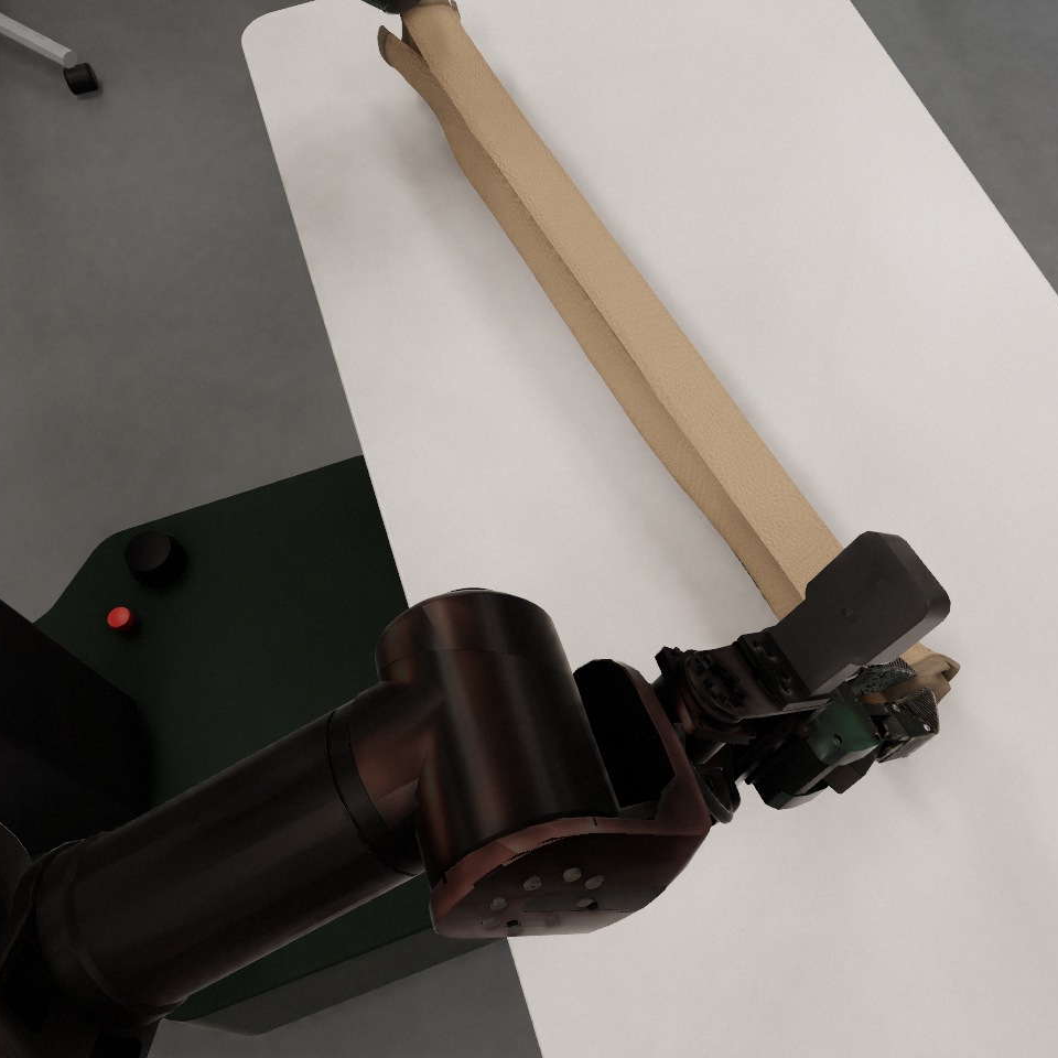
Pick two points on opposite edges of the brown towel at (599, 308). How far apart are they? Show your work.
True size: about 7.5 cm
Endpoints: (570, 330), (643, 278)
Apparent size = sqrt((643 - 570)^2 + (330 - 278)^2) = 90 px
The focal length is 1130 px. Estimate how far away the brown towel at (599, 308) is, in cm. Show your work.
Depth = focal length * true size / apparent size = 1130 * 7.5 / 90 = 94.2 cm
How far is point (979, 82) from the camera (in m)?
2.260
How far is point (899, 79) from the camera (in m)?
1.108
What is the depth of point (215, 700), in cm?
131.4
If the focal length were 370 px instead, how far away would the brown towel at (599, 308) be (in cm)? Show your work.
Depth = focal length * true size / apparent size = 370 * 7.5 / 90 = 30.8 cm
